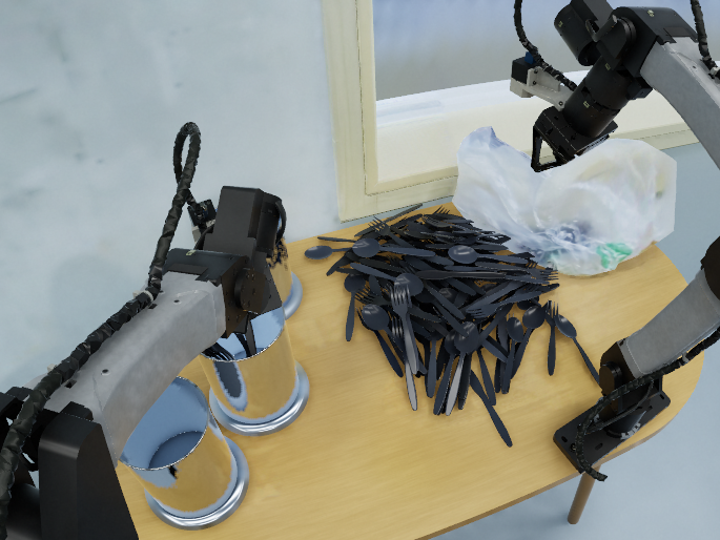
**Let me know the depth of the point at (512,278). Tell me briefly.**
I'd estimate 892 millimeters.

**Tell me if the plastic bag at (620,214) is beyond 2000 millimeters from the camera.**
nope

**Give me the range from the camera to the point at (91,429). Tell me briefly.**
The point at (91,429) sits about 244 millimeters away.

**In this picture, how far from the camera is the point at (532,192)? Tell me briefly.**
The point at (532,192) sits about 884 millimeters away.

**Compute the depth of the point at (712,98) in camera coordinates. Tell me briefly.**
Approximately 411 millimeters.

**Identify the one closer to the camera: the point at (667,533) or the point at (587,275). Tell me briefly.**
The point at (587,275) is closer.

